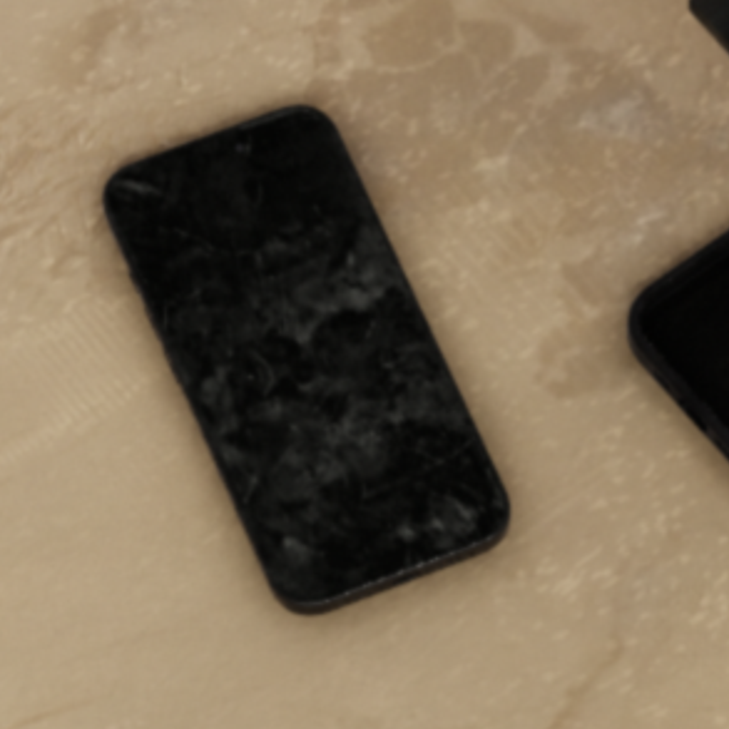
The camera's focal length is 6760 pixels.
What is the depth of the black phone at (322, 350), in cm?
191.2
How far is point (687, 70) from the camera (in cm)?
194.8
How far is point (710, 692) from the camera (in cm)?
185.9
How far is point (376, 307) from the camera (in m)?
1.901
